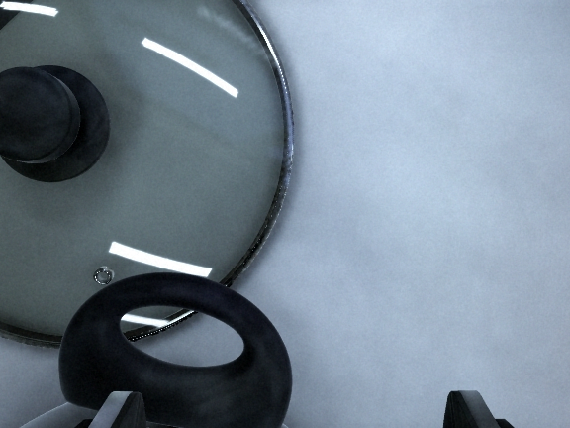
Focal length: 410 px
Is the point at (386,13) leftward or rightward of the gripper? right
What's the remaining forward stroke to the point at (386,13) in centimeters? 17.6
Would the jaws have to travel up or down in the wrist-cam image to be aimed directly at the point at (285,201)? up
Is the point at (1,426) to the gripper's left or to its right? left
